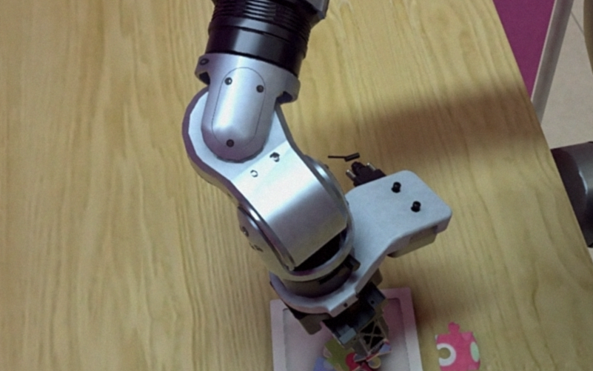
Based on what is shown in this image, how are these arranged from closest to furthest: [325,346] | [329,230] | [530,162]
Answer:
[329,230] → [325,346] → [530,162]

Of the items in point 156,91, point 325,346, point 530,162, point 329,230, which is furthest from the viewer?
point 156,91

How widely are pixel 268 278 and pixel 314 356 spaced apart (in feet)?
0.255

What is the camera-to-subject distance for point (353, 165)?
1.998ft

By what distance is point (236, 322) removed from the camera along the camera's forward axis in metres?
0.701

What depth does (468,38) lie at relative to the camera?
2.762ft

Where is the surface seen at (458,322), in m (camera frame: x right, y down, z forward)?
(0.124, 0.105, 0.688)

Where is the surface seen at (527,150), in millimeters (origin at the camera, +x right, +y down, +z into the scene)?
(198, -30, 769)

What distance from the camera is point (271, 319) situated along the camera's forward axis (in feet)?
2.280

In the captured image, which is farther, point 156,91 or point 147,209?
point 156,91

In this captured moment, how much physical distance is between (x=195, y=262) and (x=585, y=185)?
345 mm

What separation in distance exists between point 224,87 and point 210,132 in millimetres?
25

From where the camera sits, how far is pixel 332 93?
2.680 feet

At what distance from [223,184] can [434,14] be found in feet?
1.451

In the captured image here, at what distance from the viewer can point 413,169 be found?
30.17 inches

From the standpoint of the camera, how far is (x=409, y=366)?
669 millimetres

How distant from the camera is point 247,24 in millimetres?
488

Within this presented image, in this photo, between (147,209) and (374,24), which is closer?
(147,209)

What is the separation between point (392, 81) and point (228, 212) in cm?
19.7

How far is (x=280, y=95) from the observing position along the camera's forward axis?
519mm

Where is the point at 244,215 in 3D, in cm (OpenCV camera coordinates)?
(-2.8, 1.6, 48.9)

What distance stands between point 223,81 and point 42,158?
0.366 meters

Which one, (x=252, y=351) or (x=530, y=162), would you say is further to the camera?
(x=530, y=162)
